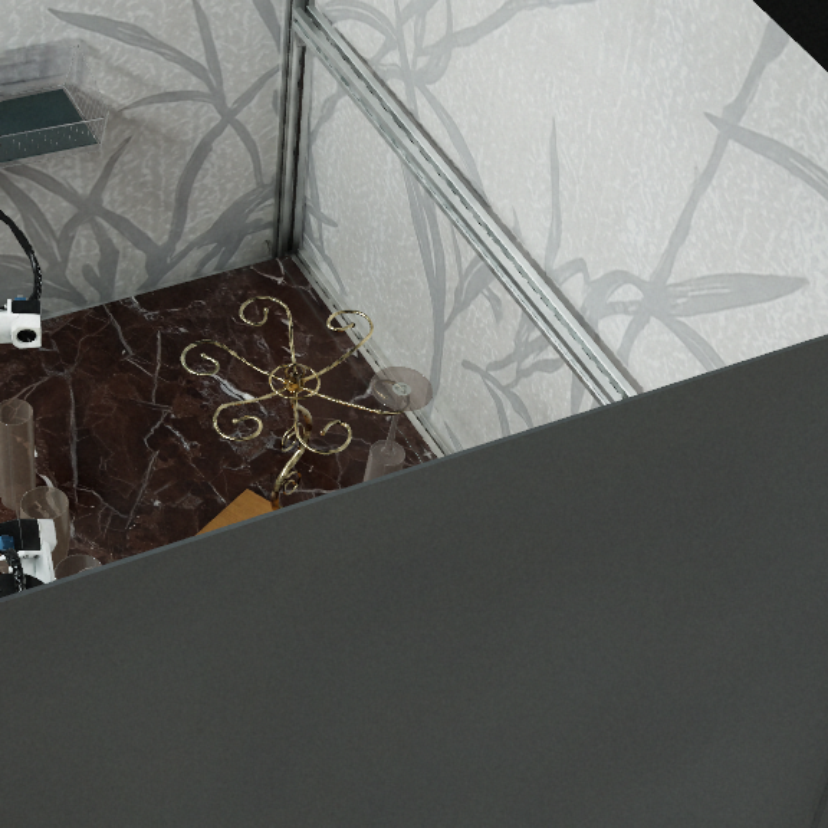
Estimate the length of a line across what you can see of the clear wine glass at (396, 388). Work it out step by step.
Physical span ≈ 7.0 cm
Edge pixels: (370, 388), (432, 388)
Apparent span = 432 - 370 = 62 px
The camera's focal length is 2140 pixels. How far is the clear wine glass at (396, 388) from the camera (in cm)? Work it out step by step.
Distance = focal length * physical span / apparent span = 2140 * 7.0 / 62 = 241.6 cm
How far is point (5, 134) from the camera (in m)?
2.631
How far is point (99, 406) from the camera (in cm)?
278.1
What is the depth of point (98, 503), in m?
2.659
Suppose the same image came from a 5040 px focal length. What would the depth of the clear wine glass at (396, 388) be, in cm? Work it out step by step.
Distance = focal length * physical span / apparent span = 5040 * 7.0 / 62 = 569.0 cm
